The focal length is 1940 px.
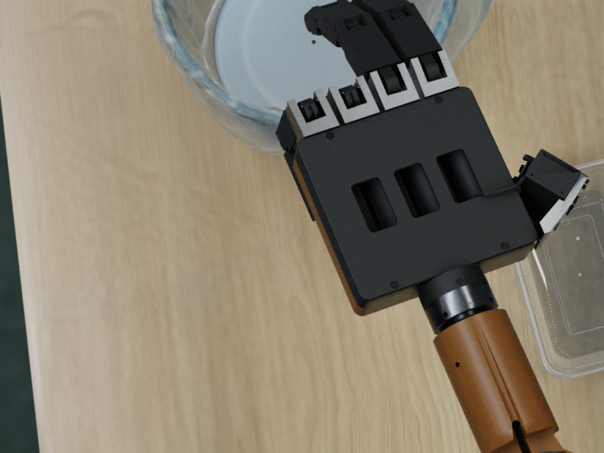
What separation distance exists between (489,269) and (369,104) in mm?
134

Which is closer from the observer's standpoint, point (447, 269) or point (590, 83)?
point (447, 269)

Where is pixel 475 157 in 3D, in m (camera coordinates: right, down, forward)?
(0.114, -0.045, 1.270)

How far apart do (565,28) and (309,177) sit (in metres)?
0.55

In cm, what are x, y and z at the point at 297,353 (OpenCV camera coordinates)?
(-0.4, 11.1, 171.0)

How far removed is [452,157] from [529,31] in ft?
1.58

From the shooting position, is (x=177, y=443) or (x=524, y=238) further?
(x=177, y=443)

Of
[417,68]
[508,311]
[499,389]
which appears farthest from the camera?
[508,311]

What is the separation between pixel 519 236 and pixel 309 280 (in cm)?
48.4

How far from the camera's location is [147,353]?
5.633ft

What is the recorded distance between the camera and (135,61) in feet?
5.74

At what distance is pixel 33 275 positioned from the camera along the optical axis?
173.0 cm

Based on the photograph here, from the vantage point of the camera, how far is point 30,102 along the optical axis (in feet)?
5.74

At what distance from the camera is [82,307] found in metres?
1.73

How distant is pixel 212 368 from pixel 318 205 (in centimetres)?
48.4

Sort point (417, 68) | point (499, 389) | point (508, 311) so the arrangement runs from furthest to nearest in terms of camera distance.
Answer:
1. point (508, 311)
2. point (417, 68)
3. point (499, 389)

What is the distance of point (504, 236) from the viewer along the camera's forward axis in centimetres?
125.2

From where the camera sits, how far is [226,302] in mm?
1718

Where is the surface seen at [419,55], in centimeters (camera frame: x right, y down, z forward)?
(7.9, -11.5, 129.9)

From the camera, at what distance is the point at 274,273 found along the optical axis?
1719mm

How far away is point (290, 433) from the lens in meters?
1.70

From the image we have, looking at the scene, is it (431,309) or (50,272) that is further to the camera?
(50,272)

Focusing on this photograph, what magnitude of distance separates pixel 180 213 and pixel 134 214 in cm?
4.2
